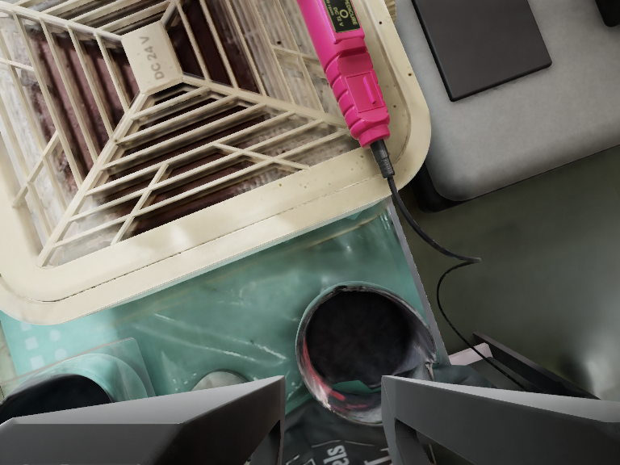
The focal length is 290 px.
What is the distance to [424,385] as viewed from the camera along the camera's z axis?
0.201 feet

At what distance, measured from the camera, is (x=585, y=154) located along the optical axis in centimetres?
43.0

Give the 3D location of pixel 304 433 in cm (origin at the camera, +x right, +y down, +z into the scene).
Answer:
(-0.3, 13.4, 19.3)

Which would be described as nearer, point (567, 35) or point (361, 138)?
point (361, 138)

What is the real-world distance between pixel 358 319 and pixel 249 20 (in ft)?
0.63

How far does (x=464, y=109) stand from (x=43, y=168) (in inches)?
18.16

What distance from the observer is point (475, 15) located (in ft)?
1.33

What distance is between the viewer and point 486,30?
15.91 inches

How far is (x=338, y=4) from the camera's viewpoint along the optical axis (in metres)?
0.12

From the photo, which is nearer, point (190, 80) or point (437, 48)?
point (190, 80)

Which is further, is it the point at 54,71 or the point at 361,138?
the point at 54,71

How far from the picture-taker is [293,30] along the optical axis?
15.1cm

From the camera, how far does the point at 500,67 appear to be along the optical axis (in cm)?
40.2

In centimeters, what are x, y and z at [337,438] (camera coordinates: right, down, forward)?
(1.9, 14.4, 20.2)

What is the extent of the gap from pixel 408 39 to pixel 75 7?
409 mm

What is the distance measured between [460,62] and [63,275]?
0.49m

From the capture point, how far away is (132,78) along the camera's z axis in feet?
0.50
